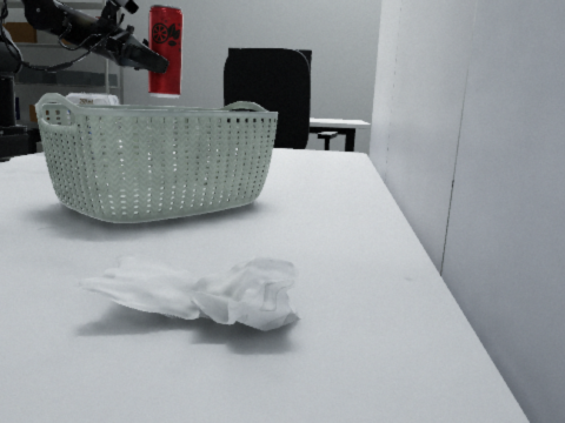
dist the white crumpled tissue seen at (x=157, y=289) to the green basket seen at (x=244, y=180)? about 0.238 m
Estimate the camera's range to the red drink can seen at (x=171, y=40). about 0.795 m
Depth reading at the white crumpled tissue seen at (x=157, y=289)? about 0.231 m
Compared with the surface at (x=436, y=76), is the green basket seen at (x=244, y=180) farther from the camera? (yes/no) yes
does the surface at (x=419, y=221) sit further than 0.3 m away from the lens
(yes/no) yes
